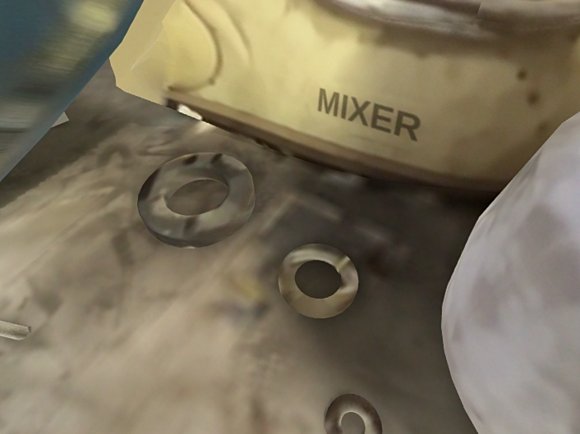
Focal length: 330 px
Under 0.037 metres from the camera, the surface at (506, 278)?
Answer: no
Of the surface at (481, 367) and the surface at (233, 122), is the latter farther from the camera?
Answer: yes
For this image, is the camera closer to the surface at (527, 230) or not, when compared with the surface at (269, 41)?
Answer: yes
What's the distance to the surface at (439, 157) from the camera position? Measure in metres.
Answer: 0.162
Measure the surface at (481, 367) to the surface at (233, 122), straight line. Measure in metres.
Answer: 0.168
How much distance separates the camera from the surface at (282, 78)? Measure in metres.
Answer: 0.175
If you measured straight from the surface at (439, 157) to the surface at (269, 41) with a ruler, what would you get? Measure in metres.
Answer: 0.106
